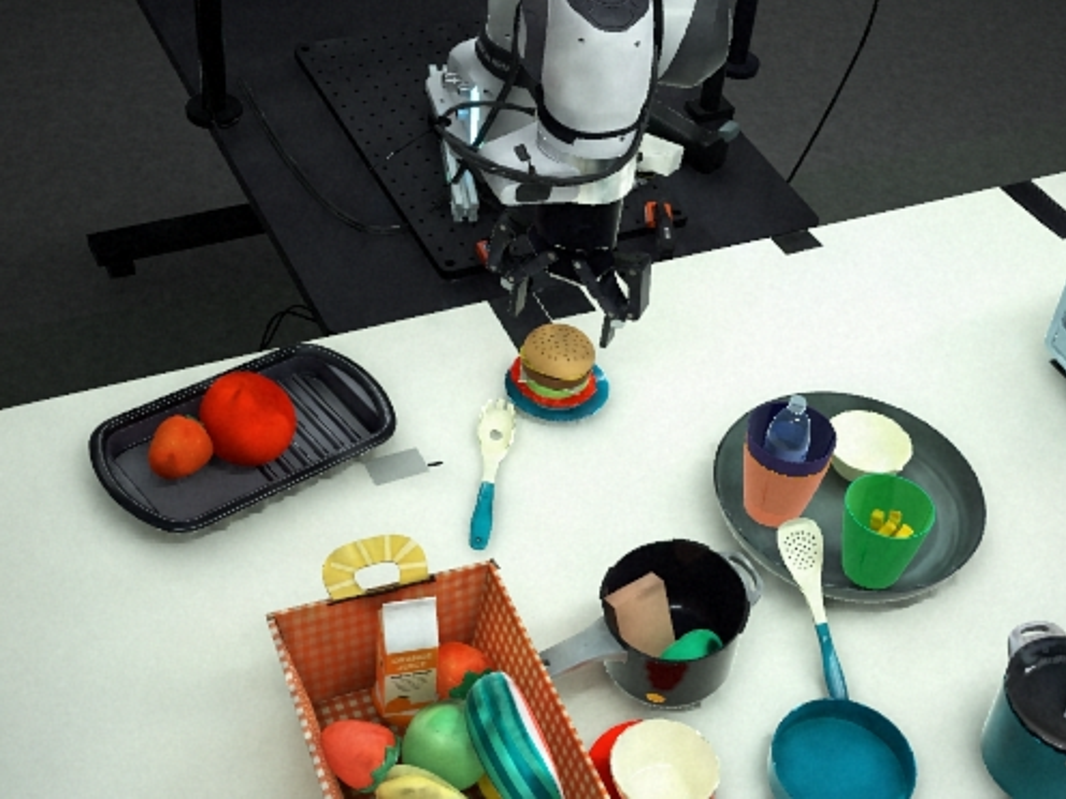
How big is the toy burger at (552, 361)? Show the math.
True span ≈ 7.7 cm
Opposite edges: (552, 324), (552, 407)
Span in pixels = 407 - 324 = 83 px
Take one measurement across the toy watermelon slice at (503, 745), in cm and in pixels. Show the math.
True span ≈ 4.8 cm
Opposite edges: (477, 757), (540, 730)
Span in pixels = √((540 - 477)² + (757 - 730)²) = 69 px
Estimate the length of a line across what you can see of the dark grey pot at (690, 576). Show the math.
True span ≈ 12.7 cm
Opposite edges: (631, 696), (671, 539)
Span in pixels = √((671 - 631)² + (696 - 539)²) = 162 px
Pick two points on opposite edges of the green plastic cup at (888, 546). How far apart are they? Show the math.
True span ≈ 9.5 cm
Opposite edges: (888, 475), (888, 586)
Span in pixels = 586 - 475 = 111 px
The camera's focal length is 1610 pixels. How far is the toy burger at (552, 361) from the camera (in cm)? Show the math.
Distance = focal length · true span / span in pixels = 1610 · 7.7 / 83 = 149.4 cm
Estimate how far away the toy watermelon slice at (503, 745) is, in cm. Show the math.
Distance = focal length · true span / span in pixels = 1610 · 4.8 / 69 = 112.0 cm
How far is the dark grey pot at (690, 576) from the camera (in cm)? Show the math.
Distance = focal length · true span / span in pixels = 1610 · 12.7 / 162 = 126.2 cm
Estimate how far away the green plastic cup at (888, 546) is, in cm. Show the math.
Distance = focal length · true span / span in pixels = 1610 · 9.5 / 111 = 137.8 cm
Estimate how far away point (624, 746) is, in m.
1.209
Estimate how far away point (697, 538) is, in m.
1.424
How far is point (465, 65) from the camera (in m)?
1.793
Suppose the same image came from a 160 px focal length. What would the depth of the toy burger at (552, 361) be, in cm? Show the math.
Distance = focal length · true span / span in pixels = 160 · 7.7 / 83 = 14.8 cm
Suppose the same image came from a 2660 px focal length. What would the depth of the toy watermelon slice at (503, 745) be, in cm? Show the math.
Distance = focal length · true span / span in pixels = 2660 · 4.8 / 69 = 185.0 cm
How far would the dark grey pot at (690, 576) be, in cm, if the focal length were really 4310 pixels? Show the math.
Distance = focal length · true span / span in pixels = 4310 · 12.7 / 162 = 337.9 cm
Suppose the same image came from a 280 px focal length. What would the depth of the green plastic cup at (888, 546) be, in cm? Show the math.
Distance = focal length · true span / span in pixels = 280 · 9.5 / 111 = 24.0 cm
